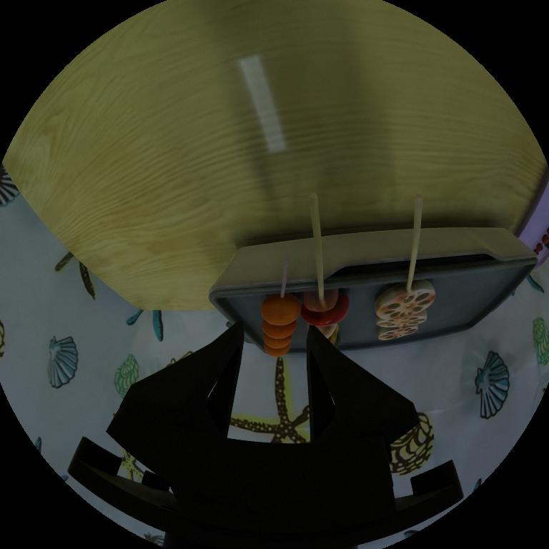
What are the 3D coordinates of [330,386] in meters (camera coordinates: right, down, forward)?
(0.020, 0.040, 0.063)

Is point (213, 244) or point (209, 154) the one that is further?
point (213, 244)

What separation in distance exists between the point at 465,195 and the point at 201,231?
282 mm

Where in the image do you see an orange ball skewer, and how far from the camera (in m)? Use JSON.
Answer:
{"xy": [276, 310], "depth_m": 0.145}

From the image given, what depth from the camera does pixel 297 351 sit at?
29.3 centimetres

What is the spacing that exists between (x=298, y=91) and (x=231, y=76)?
45 mm

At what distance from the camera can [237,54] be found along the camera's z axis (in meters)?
0.07

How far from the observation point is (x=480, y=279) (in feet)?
0.43

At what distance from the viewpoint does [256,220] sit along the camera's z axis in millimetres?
189

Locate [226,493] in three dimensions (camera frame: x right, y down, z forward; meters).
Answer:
(-0.010, 0.045, 0.023)

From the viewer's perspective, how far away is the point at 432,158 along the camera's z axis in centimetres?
11.2

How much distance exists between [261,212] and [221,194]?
0.04m

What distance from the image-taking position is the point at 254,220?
189 mm

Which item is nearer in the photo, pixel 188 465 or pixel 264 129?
pixel 188 465

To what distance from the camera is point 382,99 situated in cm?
8.7

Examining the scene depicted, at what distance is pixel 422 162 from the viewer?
0.12m

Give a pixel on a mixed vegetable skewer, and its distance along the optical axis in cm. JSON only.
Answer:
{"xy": [322, 307], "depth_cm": 14.2}

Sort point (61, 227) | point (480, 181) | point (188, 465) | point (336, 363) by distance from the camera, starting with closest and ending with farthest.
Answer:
point (188, 465) < point (336, 363) < point (480, 181) < point (61, 227)

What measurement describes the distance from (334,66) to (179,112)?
111mm
